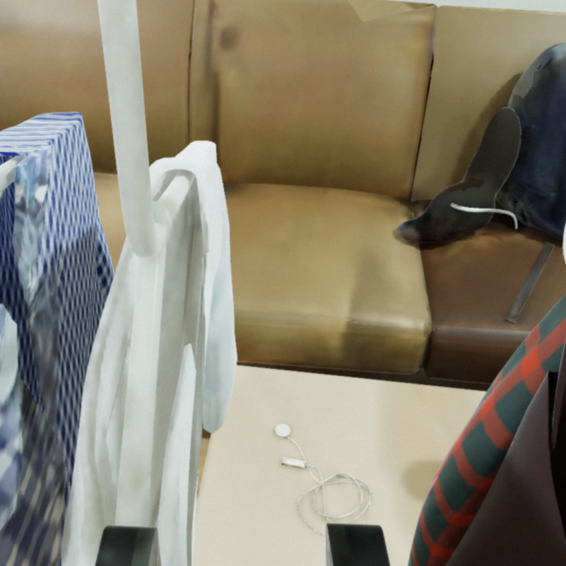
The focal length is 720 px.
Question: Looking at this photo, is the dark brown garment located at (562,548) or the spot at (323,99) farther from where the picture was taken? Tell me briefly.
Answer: The spot at (323,99).

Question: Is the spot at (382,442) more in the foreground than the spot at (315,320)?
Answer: yes

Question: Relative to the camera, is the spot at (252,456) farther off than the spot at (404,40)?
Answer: no

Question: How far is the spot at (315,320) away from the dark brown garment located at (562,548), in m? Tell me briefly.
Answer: Roughly 1.12 m in a straight line.

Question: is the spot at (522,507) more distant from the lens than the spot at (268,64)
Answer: no

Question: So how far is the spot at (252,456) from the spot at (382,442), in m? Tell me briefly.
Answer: Around 0.22 m, point to point.

